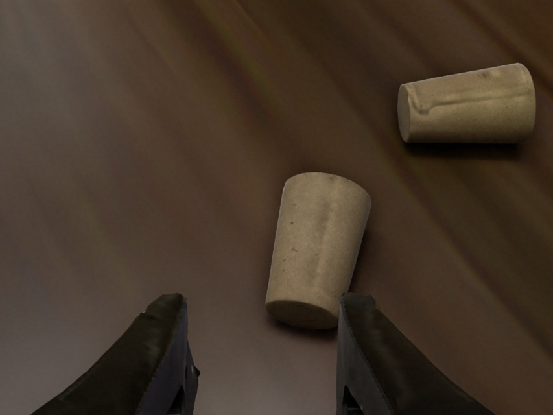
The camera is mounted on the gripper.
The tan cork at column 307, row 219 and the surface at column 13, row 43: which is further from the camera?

the surface at column 13, row 43

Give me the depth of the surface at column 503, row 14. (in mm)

around 221 mm

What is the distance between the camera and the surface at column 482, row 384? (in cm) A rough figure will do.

around 16 cm

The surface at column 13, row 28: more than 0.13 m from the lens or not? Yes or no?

yes

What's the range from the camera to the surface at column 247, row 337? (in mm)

around 159 mm

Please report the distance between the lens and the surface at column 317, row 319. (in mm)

around 154 mm

